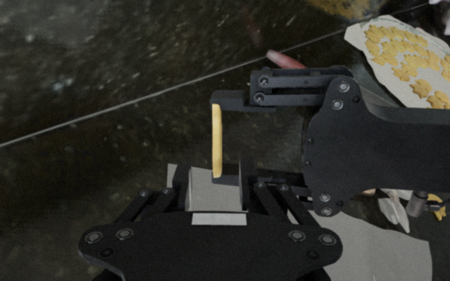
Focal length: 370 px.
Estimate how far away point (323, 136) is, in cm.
20.6
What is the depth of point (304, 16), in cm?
62.2
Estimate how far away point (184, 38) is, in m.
0.43
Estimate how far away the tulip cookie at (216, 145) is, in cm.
22.3
